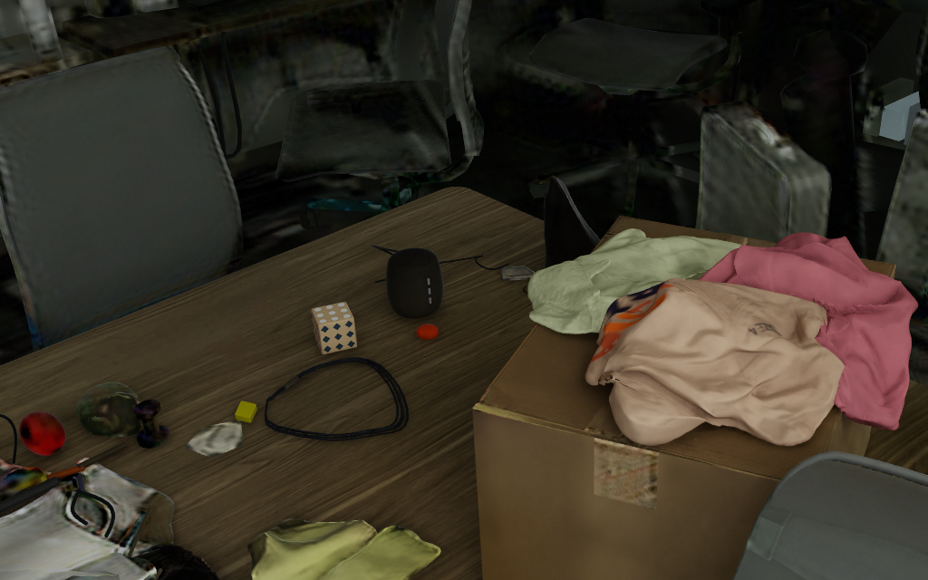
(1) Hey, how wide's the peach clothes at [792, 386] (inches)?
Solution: 9.7
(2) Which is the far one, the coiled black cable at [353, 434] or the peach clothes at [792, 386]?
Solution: coiled black cable
